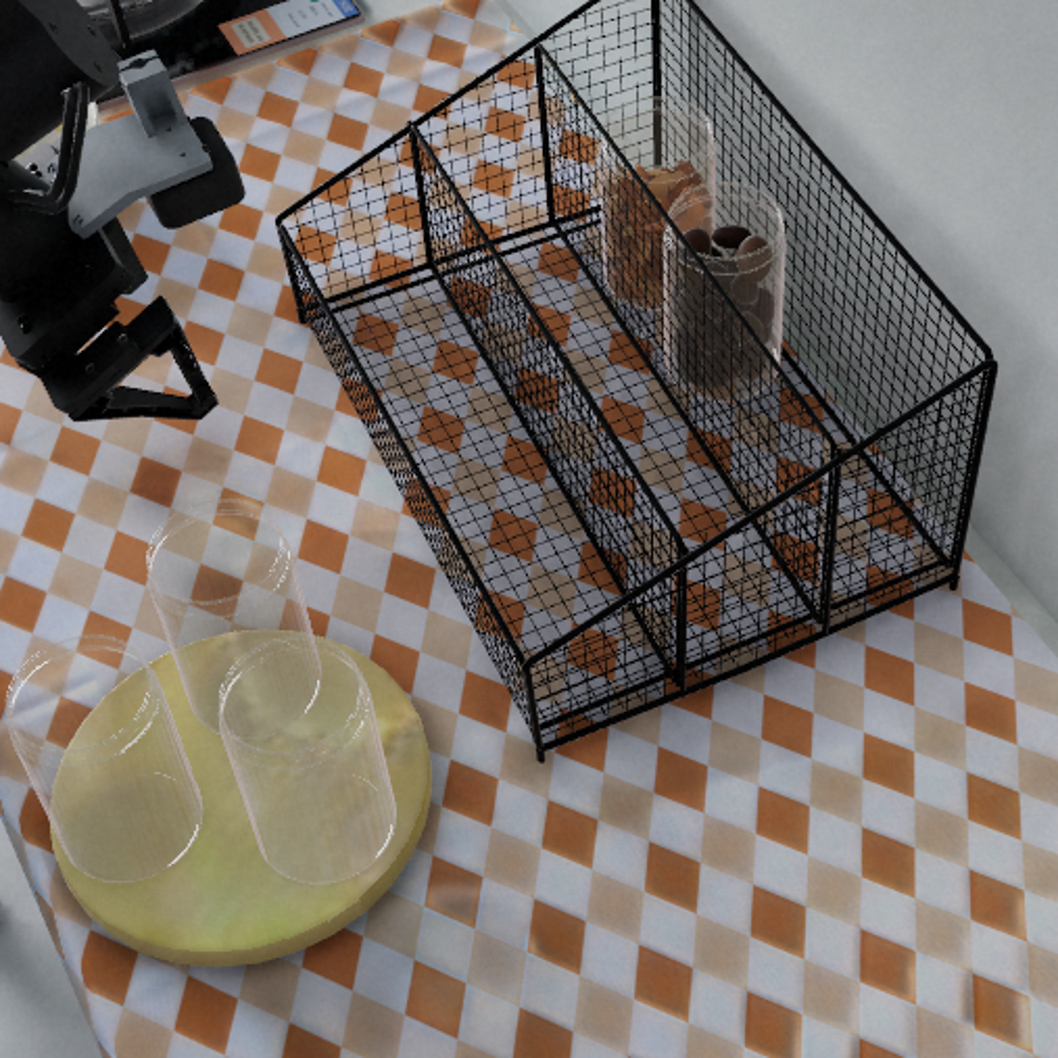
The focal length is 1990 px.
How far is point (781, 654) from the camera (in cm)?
123.0
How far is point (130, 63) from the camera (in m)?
0.909
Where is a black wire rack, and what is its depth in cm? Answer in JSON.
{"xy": [958, 543], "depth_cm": 123.8}
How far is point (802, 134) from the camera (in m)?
1.239
